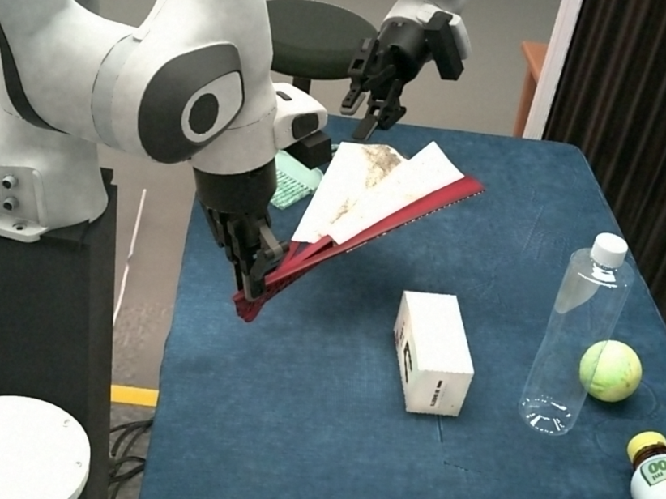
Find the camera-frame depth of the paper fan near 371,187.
114.1 centimeters

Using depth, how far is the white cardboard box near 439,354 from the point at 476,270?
26.7 centimeters

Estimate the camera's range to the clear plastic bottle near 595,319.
92.6 centimeters

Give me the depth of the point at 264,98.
82.1 centimeters

